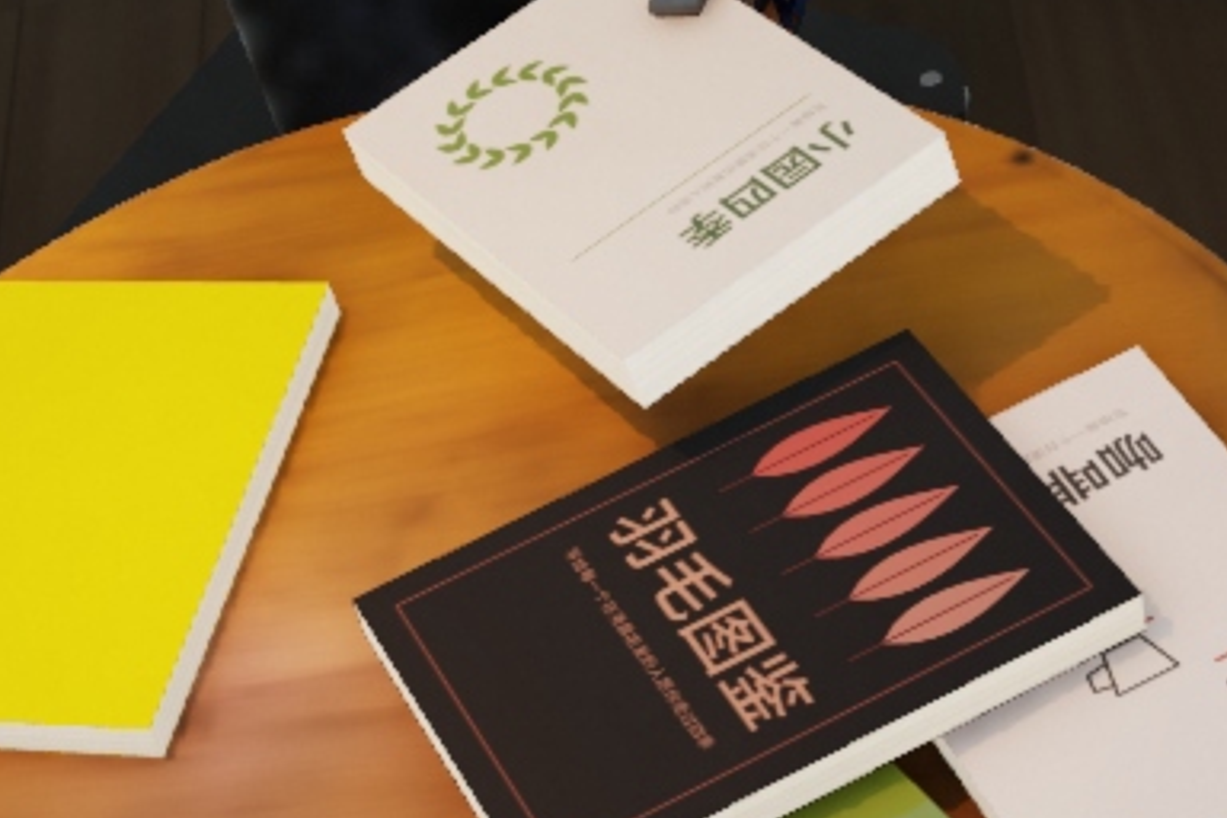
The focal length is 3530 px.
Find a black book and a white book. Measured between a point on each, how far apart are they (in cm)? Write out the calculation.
Black book: pixel (679, 589), depth ≈ 126.0 cm
White book: pixel (525, 145), depth ≈ 138.2 cm
Difference across the image ≈ 17.6 cm
Depth difference = 138.2 − 126.0 = 12.2 cm
Straight-line distance = √(difference across the image² + depth difference²) = √(17.6² + 12.2²) = 21.4 cm
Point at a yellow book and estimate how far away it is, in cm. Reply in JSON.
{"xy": [123, 464], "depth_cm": 140.7}
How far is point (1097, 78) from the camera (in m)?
2.585
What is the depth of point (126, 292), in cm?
148.1
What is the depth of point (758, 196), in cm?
131.4
